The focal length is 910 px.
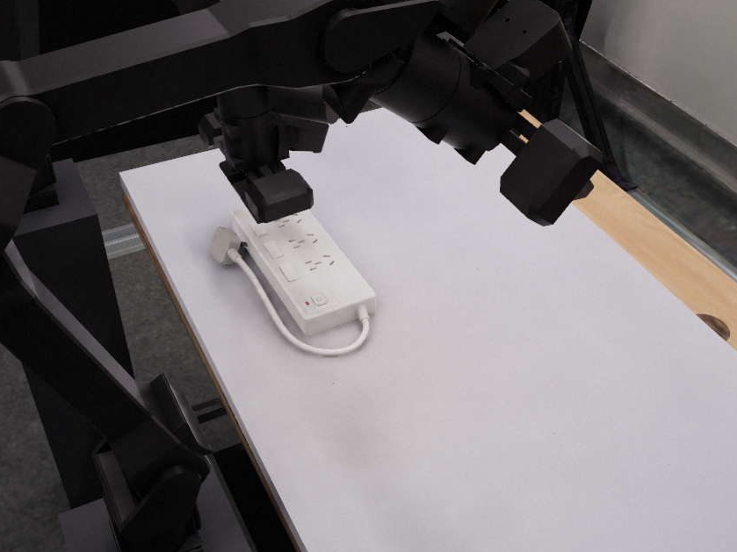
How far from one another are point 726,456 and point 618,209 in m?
0.412

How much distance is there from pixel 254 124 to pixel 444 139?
343 millimetres

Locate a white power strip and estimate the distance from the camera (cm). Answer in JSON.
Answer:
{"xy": [308, 297], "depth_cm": 97.2}

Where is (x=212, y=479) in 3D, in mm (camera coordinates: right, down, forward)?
(-142, 185, 829)

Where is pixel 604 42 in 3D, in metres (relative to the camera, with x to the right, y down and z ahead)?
(0.661, -0.654, 2.575)

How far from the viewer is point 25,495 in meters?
1.547

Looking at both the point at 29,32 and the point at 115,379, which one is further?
the point at 29,32

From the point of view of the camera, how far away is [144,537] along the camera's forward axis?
69.1cm

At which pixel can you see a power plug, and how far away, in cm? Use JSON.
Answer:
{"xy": [228, 247], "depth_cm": 103.2}

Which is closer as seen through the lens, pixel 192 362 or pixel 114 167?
pixel 192 362

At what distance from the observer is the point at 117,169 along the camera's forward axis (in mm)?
2289

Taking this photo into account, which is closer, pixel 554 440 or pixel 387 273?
pixel 554 440

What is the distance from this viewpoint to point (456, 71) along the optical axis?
1.929 feet

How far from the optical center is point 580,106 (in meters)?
2.228

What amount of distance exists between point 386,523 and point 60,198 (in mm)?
627

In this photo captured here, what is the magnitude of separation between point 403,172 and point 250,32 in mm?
705

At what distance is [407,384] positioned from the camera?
917 mm

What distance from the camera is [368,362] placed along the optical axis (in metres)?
0.940

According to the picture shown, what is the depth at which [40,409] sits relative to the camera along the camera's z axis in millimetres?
1277
